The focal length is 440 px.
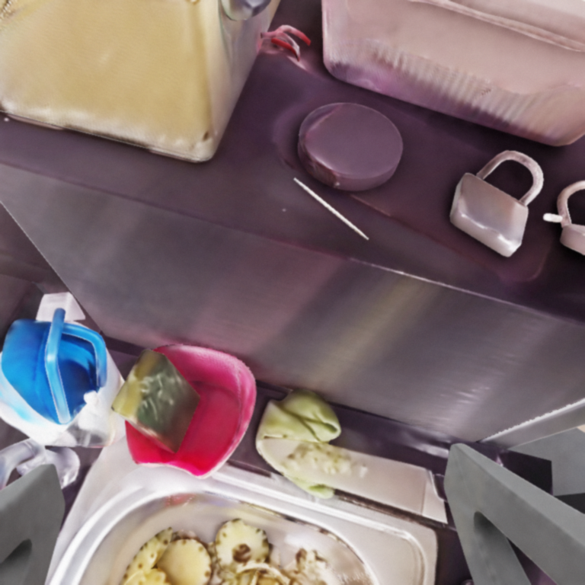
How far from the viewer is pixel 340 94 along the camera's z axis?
1.076ft

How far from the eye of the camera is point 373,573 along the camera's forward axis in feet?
1.446

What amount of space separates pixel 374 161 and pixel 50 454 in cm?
39.5

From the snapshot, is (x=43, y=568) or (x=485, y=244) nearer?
(x=43, y=568)

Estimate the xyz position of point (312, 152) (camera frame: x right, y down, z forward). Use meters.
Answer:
(0.013, -0.088, 0.280)

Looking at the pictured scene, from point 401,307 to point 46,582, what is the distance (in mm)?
417

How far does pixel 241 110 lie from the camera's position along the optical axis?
1.021 feet

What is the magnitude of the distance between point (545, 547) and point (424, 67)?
296 millimetres

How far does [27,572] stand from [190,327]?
34.7cm

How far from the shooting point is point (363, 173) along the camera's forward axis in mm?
276

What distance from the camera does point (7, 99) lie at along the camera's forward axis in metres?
0.278

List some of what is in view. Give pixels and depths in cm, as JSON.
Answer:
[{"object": "red sponge holder", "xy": [238, 399], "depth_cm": 50.6}, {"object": "green sponge", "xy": [172, 407], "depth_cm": 45.3}, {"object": "white flat slab", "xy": [391, 481], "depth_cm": 46.3}, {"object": "pineapple end slice", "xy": [190, 564], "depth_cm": 53.9}, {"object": "round flat disc", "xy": [350, 162], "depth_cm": 27.9}, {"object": "green cloth", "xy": [311, 426], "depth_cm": 47.4}]

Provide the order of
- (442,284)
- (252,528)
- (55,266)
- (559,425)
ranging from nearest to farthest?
(442,284) → (55,266) → (559,425) → (252,528)

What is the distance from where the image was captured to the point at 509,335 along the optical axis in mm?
286

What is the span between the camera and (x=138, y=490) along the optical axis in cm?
46.0

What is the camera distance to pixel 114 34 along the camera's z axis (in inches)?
8.69

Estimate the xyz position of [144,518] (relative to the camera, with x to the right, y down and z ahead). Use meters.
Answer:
(-0.164, 0.250, 0.493)

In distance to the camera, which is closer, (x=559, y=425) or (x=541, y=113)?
(x=541, y=113)
